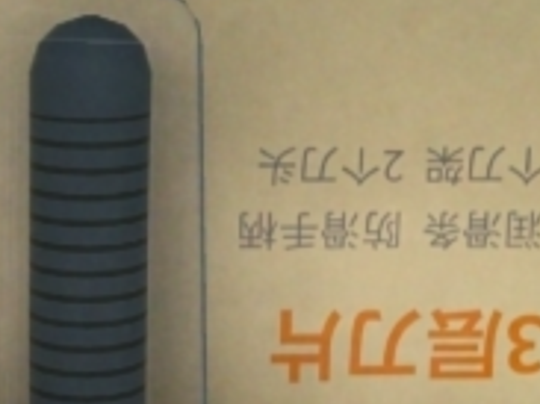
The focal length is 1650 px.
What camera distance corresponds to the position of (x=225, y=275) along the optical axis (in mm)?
152

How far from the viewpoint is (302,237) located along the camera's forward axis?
0.152 metres

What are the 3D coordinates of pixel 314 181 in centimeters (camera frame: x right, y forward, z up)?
(0.4, 15.1, 0.2)

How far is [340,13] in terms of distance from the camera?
14.8cm

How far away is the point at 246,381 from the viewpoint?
6.07 inches

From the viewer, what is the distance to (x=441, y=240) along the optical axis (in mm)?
153

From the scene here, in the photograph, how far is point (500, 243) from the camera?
154mm

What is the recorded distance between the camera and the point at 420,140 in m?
0.151

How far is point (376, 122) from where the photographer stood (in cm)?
15.1

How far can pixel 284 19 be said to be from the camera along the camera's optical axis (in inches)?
5.82

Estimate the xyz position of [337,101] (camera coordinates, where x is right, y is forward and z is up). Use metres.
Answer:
(0.006, 0.150, 0.009)
